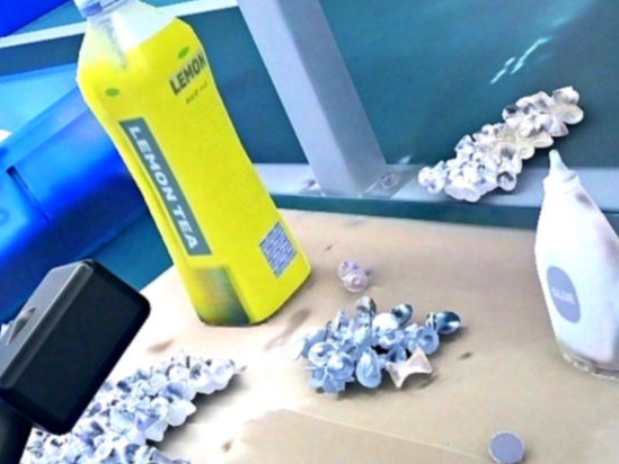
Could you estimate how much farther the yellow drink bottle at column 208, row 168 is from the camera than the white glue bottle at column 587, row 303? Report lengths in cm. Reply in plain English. Just about 15.6 cm.
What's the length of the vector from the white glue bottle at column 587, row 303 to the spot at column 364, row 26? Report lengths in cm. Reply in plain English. Best guess: 72.4 cm.
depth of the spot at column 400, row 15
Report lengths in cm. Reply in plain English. About 113.0 cm.
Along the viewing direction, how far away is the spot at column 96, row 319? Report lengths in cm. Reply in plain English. Estimated at 27.6 cm.
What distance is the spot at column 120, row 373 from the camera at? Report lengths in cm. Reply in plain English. About 63.3 cm.
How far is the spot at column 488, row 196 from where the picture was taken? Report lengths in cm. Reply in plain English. Roughly 69.1 cm.
